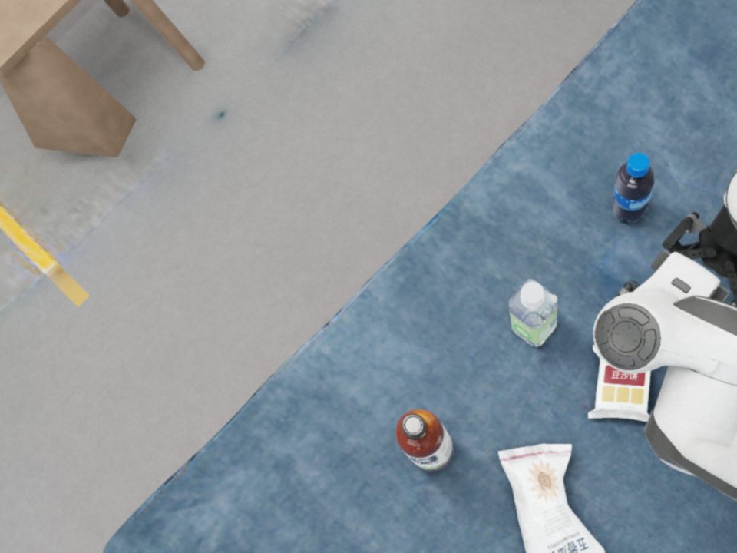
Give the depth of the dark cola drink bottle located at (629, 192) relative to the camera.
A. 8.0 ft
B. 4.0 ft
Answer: B. 4.0 ft
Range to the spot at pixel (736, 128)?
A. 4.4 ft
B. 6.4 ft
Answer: A. 4.4 ft
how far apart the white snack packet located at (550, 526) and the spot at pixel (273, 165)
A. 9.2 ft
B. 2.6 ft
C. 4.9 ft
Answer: C. 4.9 ft
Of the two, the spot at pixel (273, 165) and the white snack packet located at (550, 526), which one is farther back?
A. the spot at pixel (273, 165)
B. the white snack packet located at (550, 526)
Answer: A. the spot at pixel (273, 165)
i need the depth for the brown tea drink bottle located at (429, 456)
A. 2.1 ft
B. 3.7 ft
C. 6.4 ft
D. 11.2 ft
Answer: B. 3.7 ft
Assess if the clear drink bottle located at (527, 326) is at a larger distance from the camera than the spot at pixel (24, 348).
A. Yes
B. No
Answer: B. No
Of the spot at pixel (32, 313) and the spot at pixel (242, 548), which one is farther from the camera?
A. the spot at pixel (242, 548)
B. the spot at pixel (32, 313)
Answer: B. the spot at pixel (32, 313)
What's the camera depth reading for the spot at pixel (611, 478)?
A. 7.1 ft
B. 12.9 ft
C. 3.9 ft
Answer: C. 3.9 ft
